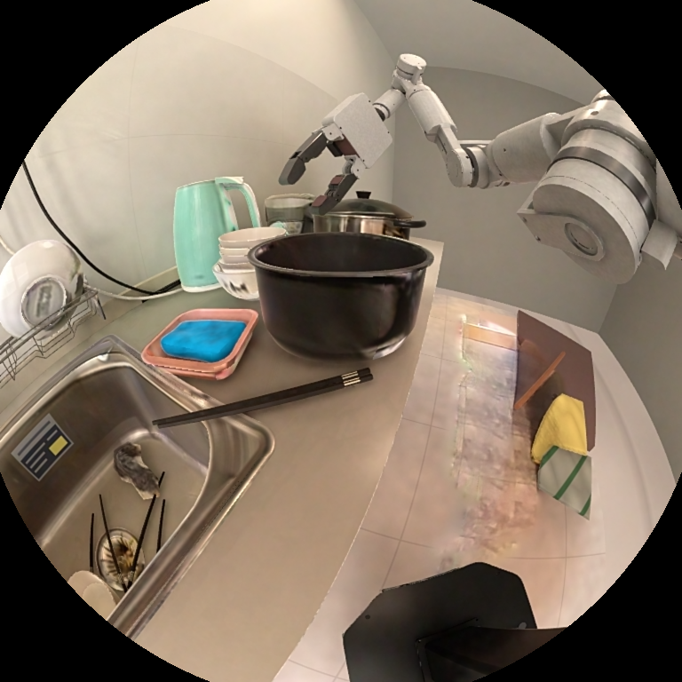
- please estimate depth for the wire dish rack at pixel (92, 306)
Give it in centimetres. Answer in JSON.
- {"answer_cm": 30.5}
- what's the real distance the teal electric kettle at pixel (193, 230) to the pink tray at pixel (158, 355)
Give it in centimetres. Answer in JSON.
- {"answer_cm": 28.3}
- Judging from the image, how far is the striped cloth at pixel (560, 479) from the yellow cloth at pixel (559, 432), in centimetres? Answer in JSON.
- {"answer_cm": 22.9}
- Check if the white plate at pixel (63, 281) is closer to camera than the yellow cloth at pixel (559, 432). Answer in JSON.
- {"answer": true}
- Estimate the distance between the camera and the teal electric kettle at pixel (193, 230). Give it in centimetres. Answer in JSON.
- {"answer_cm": 41.3}
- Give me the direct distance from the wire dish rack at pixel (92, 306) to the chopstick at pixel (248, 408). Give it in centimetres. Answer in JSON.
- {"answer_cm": 40.7}
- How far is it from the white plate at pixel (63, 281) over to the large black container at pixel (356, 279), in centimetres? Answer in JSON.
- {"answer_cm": 45.0}
